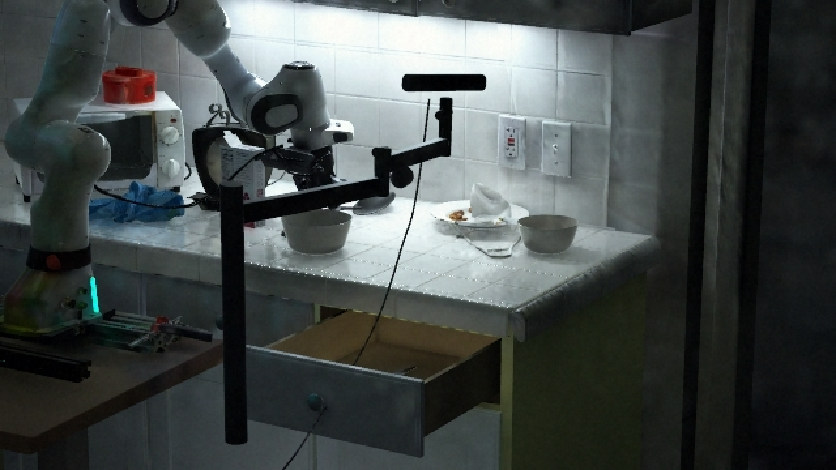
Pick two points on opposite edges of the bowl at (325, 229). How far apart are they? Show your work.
Physical span ≈ 12.9 cm
Opposite edges: (286, 235), (350, 228)
Apparent span = √((350 - 286)² + (235 - 228)²) = 64 px
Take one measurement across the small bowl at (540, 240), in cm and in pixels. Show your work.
Physical span ≈ 11.3 cm
Opposite edges: (519, 234), (576, 234)
Apparent span = 576 - 519 = 57 px
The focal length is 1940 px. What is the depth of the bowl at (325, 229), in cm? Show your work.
Depth = focal length · physical span / apparent span = 1940 · 12.9 / 64 = 391.0 cm
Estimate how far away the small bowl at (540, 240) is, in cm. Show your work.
Depth = focal length · physical span / apparent span = 1940 · 11.3 / 57 = 384.6 cm
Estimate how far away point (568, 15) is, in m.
3.713
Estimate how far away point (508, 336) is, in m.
3.567
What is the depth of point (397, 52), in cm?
428.7
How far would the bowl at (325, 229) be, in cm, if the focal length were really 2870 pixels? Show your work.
Depth = focal length · physical span / apparent span = 2870 · 12.9 / 64 = 578.5 cm
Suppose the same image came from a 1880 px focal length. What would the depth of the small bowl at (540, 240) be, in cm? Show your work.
Depth = focal length · physical span / apparent span = 1880 · 11.3 / 57 = 372.7 cm
